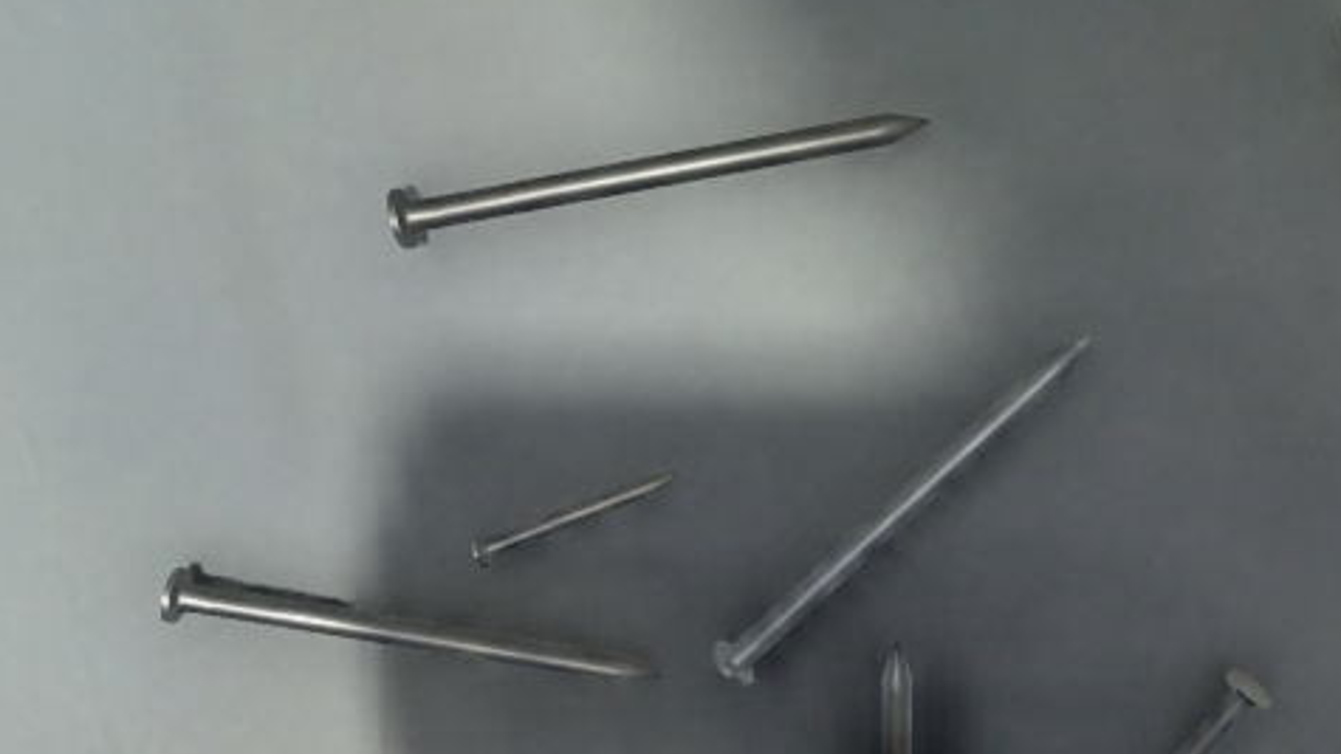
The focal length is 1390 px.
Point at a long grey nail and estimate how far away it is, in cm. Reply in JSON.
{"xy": [746, 648], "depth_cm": 16.4}
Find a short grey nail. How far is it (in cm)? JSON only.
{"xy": [582, 515], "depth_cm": 16.1}
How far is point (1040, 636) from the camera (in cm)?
16.9
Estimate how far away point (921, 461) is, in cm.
16.2
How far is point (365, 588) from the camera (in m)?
0.167
